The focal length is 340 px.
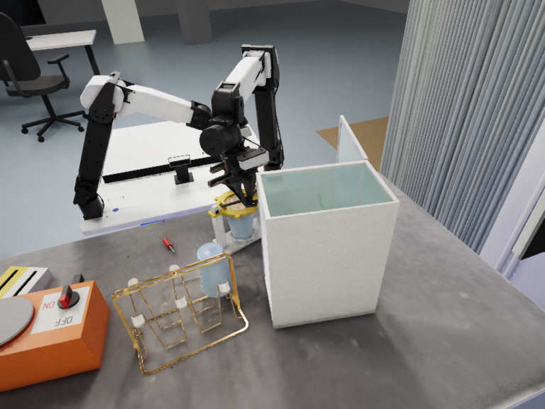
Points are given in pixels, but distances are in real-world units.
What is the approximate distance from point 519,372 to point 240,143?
719 mm

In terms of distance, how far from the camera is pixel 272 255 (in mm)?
596

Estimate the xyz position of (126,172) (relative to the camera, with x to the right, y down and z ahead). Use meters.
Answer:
(-0.526, -0.114, 1.219)

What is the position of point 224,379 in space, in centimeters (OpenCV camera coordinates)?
(-9.2, 33.5, 64.8)

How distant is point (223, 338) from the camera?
715 millimetres

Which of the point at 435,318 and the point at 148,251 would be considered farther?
the point at 148,251

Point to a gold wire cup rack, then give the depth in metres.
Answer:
[183,304], 0.620 metres

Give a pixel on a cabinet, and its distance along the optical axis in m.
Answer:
(330,272), 0.647 m

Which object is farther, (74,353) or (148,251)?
(148,251)

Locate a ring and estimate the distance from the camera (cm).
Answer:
(223, 206), 85.2 cm

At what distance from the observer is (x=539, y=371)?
636mm

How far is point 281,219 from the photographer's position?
55.0 cm

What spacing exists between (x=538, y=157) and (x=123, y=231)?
1.533m

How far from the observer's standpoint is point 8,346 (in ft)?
1.987

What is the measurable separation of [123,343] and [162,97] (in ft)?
1.958

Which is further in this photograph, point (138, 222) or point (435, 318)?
point (138, 222)

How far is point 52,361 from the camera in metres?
0.632

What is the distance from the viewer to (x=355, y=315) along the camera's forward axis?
0.746 metres

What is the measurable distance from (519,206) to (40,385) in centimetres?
172.4

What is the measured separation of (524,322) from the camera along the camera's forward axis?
0.717 metres

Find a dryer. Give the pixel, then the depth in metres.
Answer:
(56,339), 0.613 metres
